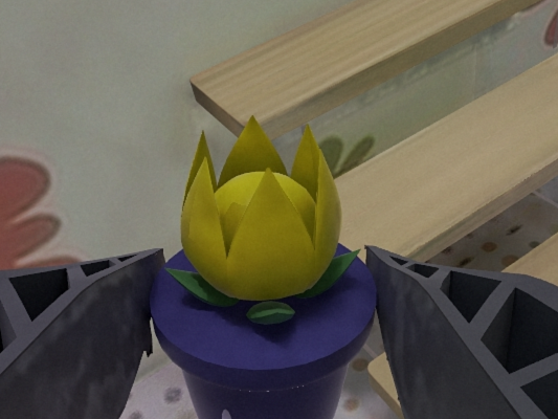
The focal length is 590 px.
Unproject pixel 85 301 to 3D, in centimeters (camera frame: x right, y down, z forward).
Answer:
(-2.4, 1.1, 7.3)

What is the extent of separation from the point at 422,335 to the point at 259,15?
0.725 feet

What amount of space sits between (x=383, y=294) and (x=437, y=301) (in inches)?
1.07

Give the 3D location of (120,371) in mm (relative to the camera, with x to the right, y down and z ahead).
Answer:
(-23, 24, 87)

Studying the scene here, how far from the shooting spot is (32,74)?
21.5 cm

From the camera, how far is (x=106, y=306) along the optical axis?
0.263 ft

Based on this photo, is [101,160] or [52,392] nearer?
[52,392]

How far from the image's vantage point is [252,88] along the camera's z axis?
0.243 metres

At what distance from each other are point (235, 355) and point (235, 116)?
153mm

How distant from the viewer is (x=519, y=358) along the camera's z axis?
7.4 cm

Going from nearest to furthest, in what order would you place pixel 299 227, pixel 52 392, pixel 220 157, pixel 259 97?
1. pixel 52 392
2. pixel 299 227
3. pixel 259 97
4. pixel 220 157

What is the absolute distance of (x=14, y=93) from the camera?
215 millimetres

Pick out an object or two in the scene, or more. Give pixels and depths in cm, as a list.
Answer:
- potted tulip figurine [237, 300]: 10.0 cm

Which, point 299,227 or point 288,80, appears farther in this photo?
point 288,80

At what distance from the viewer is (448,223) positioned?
226mm

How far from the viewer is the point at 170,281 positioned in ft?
0.345

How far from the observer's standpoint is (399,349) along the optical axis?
0.280 ft

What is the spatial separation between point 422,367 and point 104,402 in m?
0.042
